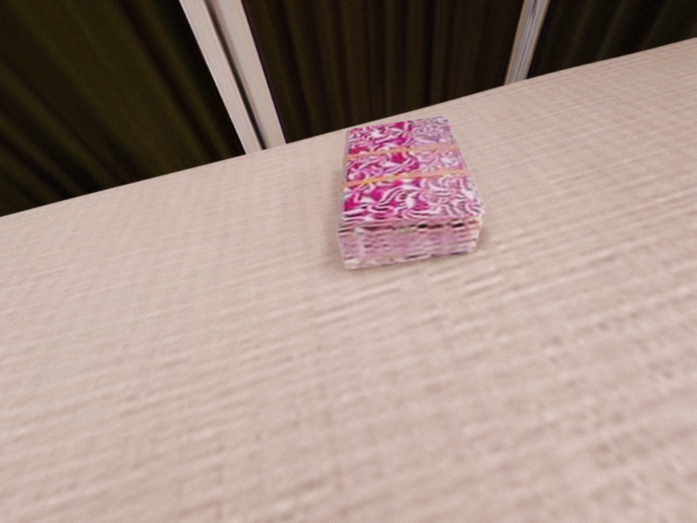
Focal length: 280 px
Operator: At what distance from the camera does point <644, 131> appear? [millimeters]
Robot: 167 millimeters
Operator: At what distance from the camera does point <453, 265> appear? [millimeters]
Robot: 122 millimeters
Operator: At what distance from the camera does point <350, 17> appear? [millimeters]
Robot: 342 millimeters
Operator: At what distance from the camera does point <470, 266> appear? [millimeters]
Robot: 120 millimeters
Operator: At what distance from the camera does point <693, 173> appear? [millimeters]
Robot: 139 millimeters
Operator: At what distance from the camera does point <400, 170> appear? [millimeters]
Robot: 134 millimeters
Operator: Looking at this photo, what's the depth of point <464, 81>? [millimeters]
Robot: 461 millimeters
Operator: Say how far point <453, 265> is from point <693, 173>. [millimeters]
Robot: 135 millimeters
